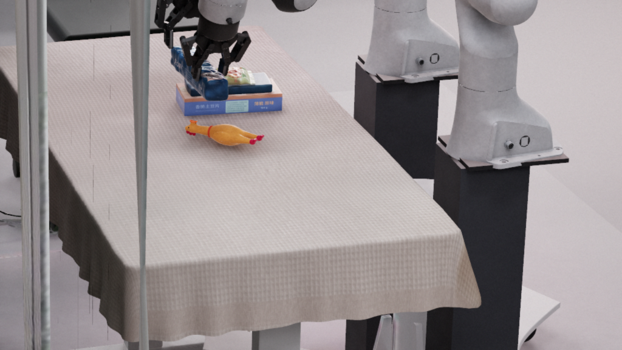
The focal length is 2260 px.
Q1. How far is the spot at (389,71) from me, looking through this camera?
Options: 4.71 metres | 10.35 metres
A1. 4.71 metres

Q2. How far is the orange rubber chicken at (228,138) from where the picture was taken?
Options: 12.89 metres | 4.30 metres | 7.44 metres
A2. 4.30 metres

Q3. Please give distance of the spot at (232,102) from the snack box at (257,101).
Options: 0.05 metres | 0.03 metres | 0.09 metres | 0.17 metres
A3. 0.05 metres

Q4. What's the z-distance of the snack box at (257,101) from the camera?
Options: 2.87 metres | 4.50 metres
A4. 4.50 metres

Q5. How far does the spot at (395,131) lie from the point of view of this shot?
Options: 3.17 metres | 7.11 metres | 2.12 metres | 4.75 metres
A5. 4.75 metres

